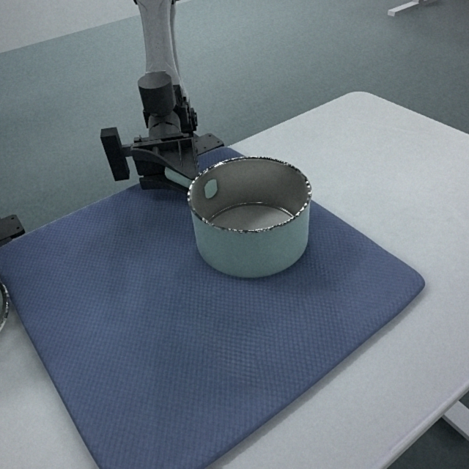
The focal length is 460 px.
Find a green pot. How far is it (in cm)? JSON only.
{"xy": [233, 207], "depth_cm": 74.0}
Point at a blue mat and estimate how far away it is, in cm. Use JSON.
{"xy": [154, 361], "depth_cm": 54.3}
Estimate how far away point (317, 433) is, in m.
0.482
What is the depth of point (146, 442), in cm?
47.1
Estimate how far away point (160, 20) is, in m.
0.833
